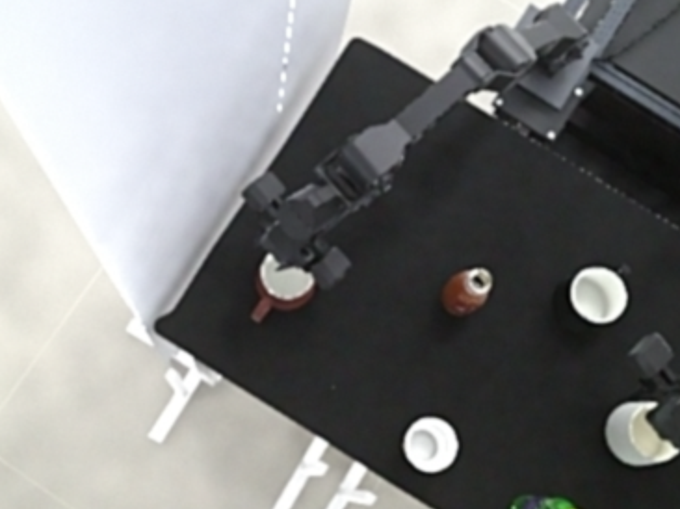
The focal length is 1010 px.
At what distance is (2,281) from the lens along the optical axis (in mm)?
2293

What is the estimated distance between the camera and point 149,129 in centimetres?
95.9

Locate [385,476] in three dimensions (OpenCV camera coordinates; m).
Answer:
(0.069, 0.339, 1.549)

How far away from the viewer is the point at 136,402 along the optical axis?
2.266 metres

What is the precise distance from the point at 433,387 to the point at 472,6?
1294 mm

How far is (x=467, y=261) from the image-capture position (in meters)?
1.635

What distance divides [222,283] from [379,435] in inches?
13.42

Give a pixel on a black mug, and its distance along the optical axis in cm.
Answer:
(604, 301), 163.6 cm

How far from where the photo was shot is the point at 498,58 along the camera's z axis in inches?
54.15

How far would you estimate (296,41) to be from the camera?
1.459 meters

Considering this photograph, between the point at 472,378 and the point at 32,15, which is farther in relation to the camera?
the point at 472,378

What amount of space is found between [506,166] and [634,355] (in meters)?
0.407

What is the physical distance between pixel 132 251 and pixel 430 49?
1.506 meters

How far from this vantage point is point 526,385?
5.256 feet

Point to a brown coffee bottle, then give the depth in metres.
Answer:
[474, 290], 1.476 metres

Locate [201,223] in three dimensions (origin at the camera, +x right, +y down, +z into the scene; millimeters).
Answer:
(-212, -47, 1542)

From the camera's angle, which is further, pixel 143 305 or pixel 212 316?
pixel 212 316

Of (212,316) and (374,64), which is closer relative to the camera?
(212,316)

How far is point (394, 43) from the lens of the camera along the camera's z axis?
8.257 ft
